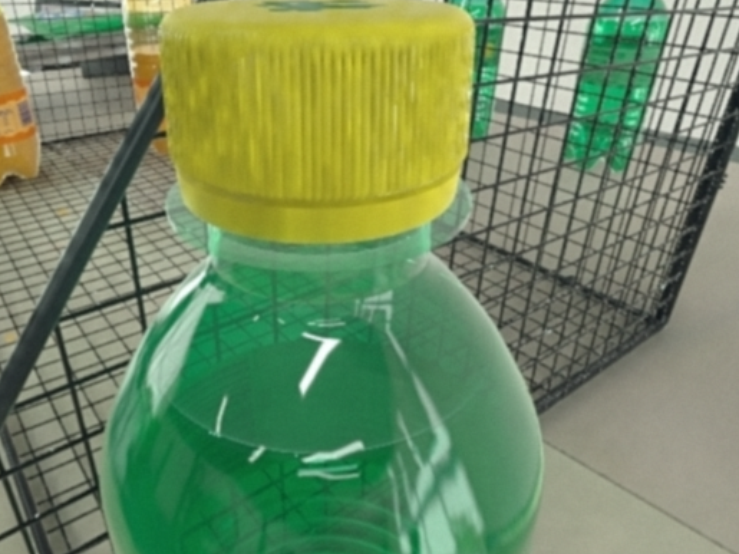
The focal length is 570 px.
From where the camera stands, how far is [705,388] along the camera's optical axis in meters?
0.255

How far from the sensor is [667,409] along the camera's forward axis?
0.243 meters

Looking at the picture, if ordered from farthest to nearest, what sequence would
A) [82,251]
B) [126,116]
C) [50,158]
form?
1. [126,116]
2. [50,158]
3. [82,251]

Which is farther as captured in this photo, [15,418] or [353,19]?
[15,418]

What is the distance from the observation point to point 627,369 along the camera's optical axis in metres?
0.264

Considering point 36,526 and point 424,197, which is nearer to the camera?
point 424,197

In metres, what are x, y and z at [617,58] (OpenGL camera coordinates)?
(0.182, 0.162, -0.434)

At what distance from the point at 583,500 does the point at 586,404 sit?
5.0 centimetres

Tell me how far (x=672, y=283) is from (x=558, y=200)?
0.166 meters

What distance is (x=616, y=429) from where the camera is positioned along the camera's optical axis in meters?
0.232

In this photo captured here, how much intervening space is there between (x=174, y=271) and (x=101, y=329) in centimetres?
6.6

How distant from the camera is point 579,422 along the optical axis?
9.22 inches

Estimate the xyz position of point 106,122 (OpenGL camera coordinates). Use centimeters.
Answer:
(-28.0, 16.5, -58.4)

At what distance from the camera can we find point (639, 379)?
258 mm

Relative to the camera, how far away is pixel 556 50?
140mm

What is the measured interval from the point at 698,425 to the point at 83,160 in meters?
0.481

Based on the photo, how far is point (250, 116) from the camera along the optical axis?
0.043 metres

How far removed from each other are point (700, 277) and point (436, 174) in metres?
0.338

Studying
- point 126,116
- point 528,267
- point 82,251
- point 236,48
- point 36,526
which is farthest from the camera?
point 126,116

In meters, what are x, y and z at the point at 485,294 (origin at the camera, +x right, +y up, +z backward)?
(0.060, -0.009, -0.305)

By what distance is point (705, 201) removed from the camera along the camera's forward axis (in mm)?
253

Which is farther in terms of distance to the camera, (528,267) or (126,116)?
(126,116)

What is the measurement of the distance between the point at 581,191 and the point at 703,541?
0.980ft
